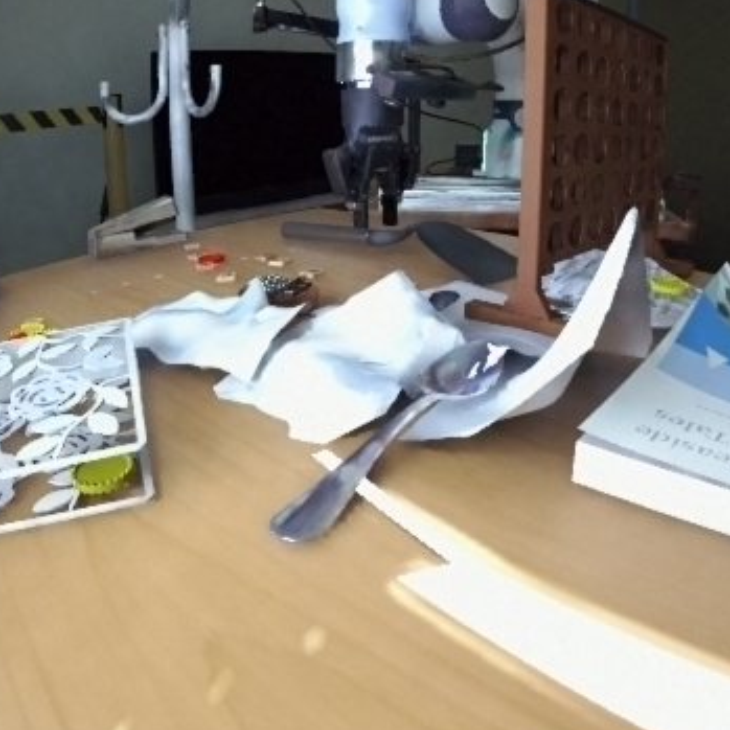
Of the two, the napkin holder @ (53, 369) and the book @ (687, 429), which is closest to the camera? Answer: The book
distance from camera to the surface at (272, 480), in mm? Answer: 272 millimetres
Checking: how far is the surface at (155, 350) from my camera right now, in mm? Answer: 396 millimetres
Depth of the silver spoon @ (446, 381) from the viewer, in mm? Answer: 347 millimetres
Give the depth of the surface at (425, 618) relative to the camera. Give it in mm. Answer: 190 millimetres
So how far away from us is the surface at (168, 588) in this picture, in mm? Answer: 208 millimetres
Give me the depth of the surface at (300, 157). Give it in mm. Answer: 2488 millimetres
What is the distance between the camera and the surface at (226, 164), in mm? Answer: 2259 millimetres
